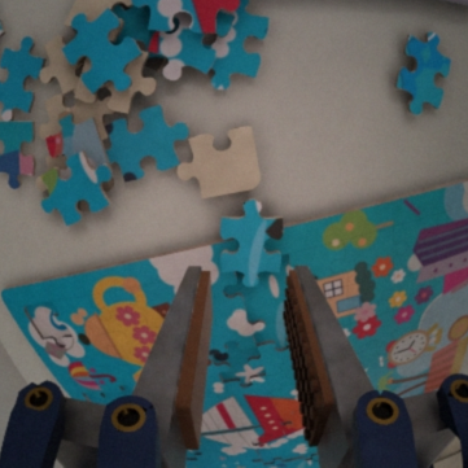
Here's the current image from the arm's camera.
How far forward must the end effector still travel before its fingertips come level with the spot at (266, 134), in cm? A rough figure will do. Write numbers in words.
five centimetres
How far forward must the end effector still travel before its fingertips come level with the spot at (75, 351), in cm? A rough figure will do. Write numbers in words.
four centimetres
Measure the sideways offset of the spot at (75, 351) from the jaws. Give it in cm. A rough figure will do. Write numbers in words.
left: eleven centimetres
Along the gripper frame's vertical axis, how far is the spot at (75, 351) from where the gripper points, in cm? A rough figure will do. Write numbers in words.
down: eight centimetres
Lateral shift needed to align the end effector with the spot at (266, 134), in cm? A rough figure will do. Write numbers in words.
right: one centimetre
